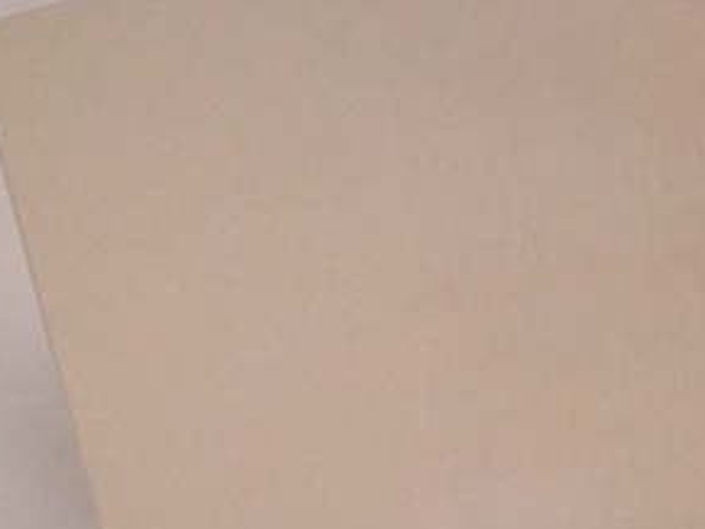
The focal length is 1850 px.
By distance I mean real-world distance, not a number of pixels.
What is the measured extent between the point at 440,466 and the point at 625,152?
68 millimetres

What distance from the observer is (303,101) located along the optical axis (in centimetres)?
33.7

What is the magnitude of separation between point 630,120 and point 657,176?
0.013 meters

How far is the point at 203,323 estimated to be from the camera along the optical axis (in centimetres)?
31.7

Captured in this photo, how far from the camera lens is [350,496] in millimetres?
299

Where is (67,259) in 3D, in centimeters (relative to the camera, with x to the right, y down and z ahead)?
(-4.9, -0.1, 32.6)

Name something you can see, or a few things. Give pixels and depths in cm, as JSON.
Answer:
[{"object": "wooden drawer box", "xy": [489, 483], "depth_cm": 29.8}]

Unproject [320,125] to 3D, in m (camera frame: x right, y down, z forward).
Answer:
(-0.006, -0.025, 0.334)

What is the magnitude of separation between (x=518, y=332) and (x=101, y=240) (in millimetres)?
75

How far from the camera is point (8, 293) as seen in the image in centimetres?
44.5

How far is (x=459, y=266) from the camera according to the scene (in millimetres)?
318

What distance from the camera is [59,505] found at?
417mm

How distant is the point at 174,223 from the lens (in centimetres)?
32.7

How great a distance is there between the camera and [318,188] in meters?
0.328
